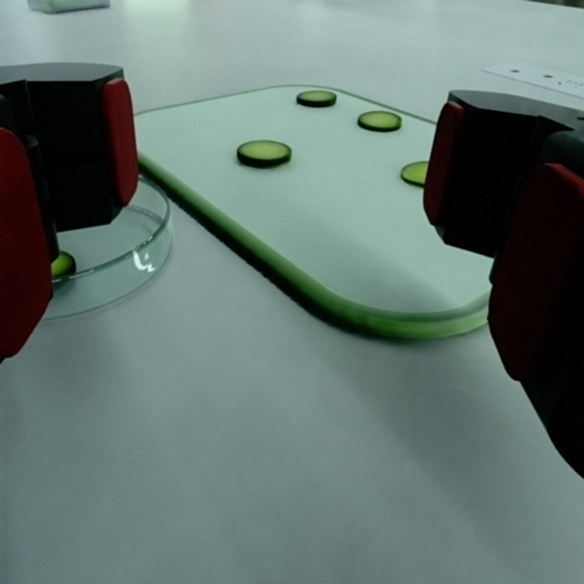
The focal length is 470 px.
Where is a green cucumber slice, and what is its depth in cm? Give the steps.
Location: (263, 153)
Opposite edges: (236, 154), (291, 154)
Size in the image = 291 − 236 = 55 px
Actual size ≈ 3.3 cm
Distance from the camera = focal length × actual size ÷ size in the image = 470 × 3.3 ÷ 55 = 28.2 cm
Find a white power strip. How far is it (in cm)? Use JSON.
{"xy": [522, 71], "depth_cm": 50.3}
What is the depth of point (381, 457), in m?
0.135
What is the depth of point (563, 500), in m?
0.126
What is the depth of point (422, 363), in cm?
16.5
